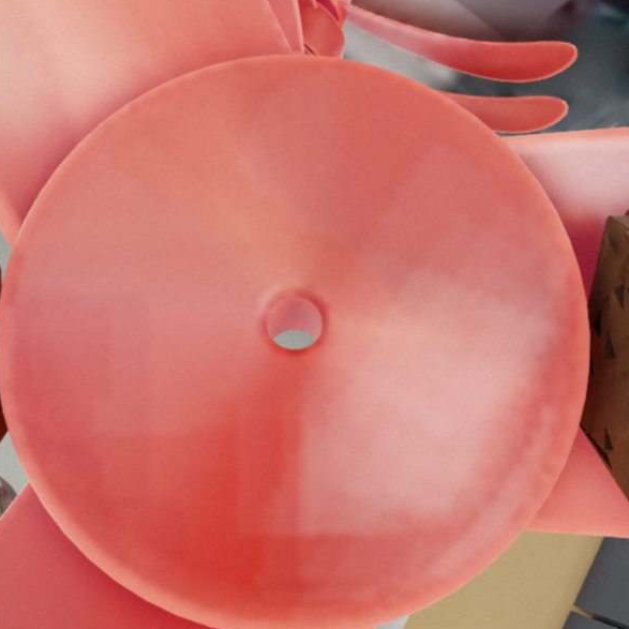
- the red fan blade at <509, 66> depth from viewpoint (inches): 19.1
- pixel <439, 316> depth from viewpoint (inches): 3.0
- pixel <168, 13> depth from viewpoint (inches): 4.1
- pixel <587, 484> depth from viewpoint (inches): 3.8
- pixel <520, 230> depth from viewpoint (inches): 3.1
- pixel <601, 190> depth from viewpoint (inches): 3.5
